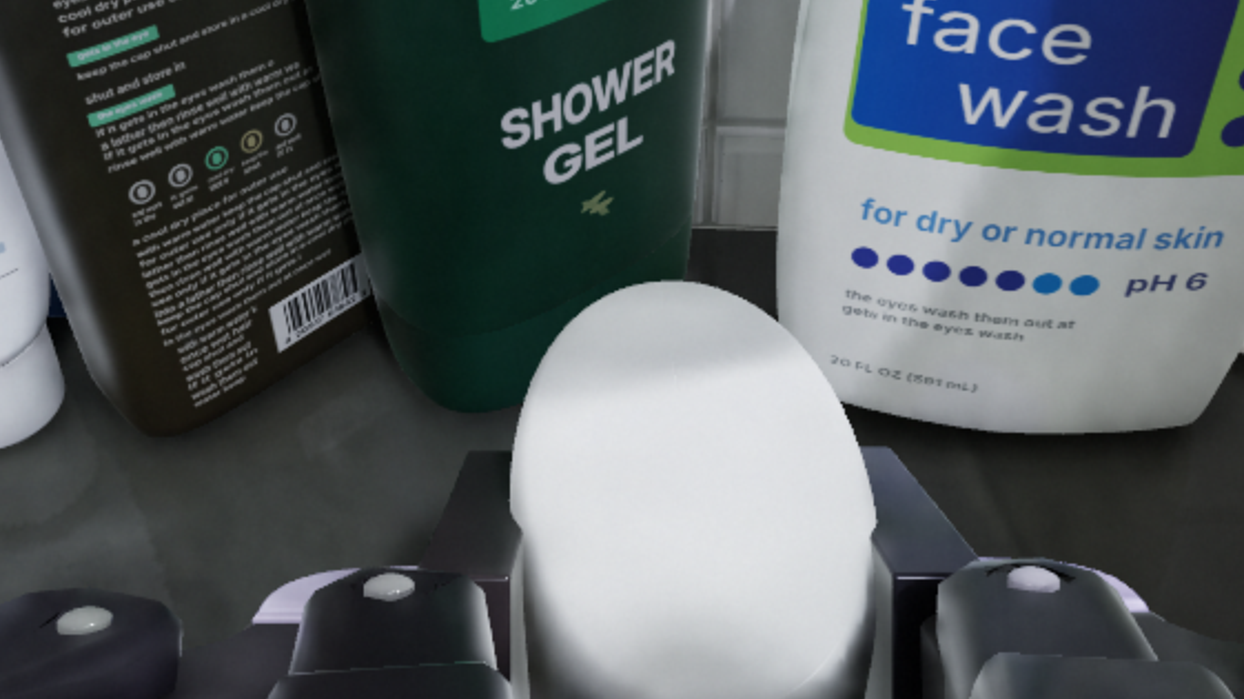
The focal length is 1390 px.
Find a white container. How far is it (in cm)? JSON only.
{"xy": [761, 509], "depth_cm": 11.1}
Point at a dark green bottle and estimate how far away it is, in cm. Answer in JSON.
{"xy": [548, 32], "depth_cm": 24.5}
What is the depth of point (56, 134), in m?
0.248
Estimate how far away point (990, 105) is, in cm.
24.5
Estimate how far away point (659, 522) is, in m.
0.110
